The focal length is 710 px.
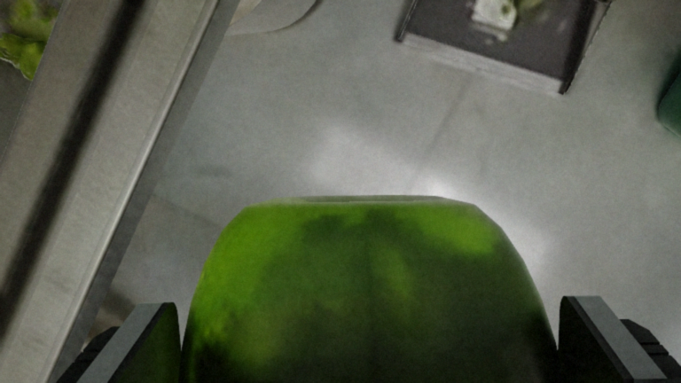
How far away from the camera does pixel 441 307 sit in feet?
0.417

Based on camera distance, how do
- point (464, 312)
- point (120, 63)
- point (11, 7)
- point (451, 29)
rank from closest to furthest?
point (464, 312) → point (120, 63) → point (11, 7) → point (451, 29)

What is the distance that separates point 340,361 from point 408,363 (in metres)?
0.012

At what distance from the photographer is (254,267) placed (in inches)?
5.25

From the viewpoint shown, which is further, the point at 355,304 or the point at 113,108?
the point at 113,108

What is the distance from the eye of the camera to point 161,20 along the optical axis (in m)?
0.289

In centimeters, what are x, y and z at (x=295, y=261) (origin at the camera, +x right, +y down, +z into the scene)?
(-0.8, 1.3, 13.1)

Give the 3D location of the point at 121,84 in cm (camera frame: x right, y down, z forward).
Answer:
(-9.2, -4.5, 29.6)

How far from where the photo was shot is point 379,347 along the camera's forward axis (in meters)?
0.127

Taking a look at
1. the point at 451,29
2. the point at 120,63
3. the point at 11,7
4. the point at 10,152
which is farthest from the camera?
the point at 451,29

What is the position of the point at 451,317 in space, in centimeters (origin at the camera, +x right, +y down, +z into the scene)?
(2.0, 2.3, 12.7)

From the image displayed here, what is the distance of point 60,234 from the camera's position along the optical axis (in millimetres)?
312

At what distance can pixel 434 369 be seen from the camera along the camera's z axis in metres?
0.124

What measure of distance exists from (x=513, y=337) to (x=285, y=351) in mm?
42

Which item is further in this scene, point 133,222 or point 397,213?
point 133,222

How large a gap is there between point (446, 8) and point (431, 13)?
0.023 meters

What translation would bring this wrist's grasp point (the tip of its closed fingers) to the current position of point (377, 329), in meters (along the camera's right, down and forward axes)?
(0.001, -0.006, -0.023)

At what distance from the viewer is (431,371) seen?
0.124 metres

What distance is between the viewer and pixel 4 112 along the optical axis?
1.760ft

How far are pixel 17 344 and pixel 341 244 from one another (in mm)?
252

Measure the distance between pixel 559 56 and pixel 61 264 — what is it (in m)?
0.891

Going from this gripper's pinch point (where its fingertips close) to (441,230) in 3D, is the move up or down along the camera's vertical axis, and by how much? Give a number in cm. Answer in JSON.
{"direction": "up", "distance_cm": 2.3}

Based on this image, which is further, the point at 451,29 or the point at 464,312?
the point at 451,29

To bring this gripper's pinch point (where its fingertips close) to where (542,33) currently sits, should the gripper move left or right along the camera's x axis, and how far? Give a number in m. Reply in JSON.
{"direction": "right", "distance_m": 0.291}

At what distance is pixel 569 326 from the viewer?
0.452 feet

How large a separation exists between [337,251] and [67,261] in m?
0.221

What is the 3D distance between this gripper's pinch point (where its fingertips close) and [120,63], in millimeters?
192
